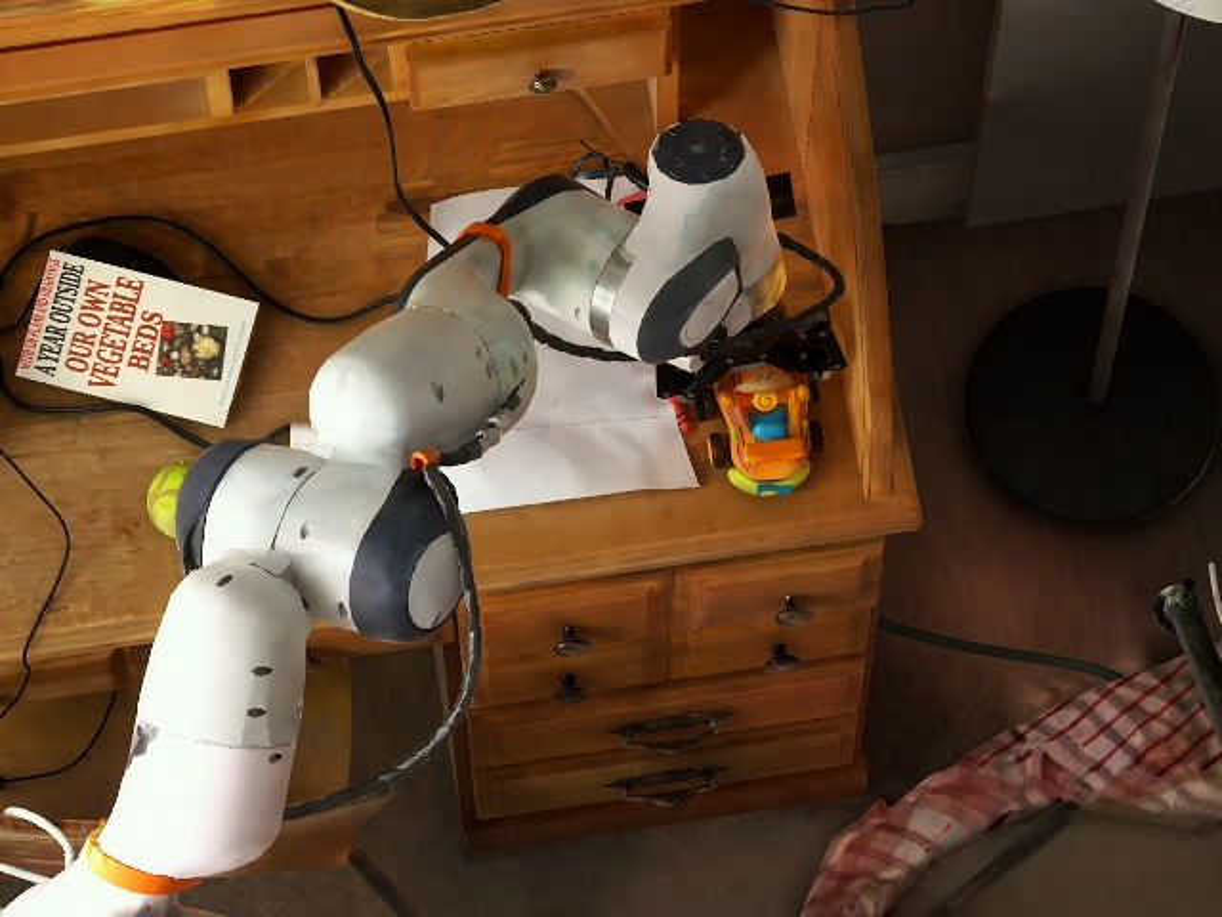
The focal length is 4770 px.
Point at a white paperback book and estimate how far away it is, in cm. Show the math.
Pixel: (201, 350)
Edge pixels: (32, 312), (244, 365)
Span in the image = √((244 - 32)² + (365 - 312)²) = 219 px
True span ≈ 17.8 cm
Distance = focal length × true span / span in the image = 4770 × 17.8 / 219 = 387.7 cm
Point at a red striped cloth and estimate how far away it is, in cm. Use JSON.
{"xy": [1125, 740], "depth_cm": 448.7}
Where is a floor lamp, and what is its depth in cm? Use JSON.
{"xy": [1077, 440], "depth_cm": 461.0}
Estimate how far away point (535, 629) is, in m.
3.904
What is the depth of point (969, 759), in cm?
449.0
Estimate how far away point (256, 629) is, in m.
3.191
